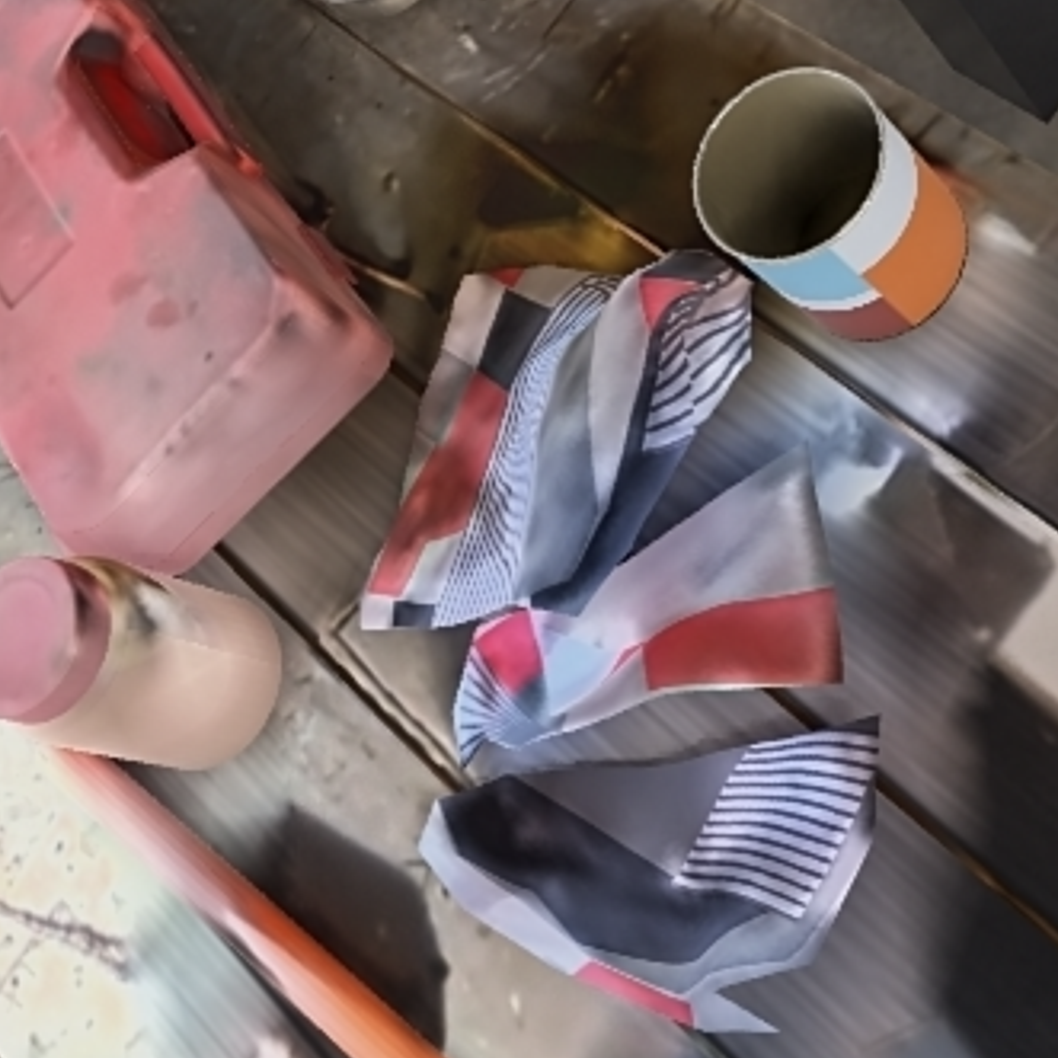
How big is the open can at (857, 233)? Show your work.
Real size ≈ 15.7 cm
Edge pixels: (728, 105), (936, 312)
Size in the image = √((936 - 728)² + (312 - 105)²) = 293 px
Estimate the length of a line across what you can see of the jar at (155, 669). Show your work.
Real size ≈ 10.7 cm
Edge pixels: (128, 760), (182, 581)
Size in the image = √((182 - 128)² + (760 - 581)²) = 187 px
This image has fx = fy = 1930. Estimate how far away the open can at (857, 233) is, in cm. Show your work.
Distance = focal length · real size / size in the image = 1930 · 15.7 / 293 = 103.4 cm
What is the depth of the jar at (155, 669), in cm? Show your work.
Distance = focal length · real size / size in the image = 1930 · 10.7 / 187 = 110.4 cm
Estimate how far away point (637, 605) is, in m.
1.02
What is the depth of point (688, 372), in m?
1.01
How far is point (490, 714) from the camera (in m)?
1.04
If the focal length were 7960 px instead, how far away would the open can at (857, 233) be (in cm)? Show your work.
Distance = focal length · real size / size in the image = 7960 · 15.7 / 293 = 426.5 cm
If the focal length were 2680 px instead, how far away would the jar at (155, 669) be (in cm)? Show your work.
Distance = focal length · real size / size in the image = 2680 · 10.7 / 187 = 153.3 cm
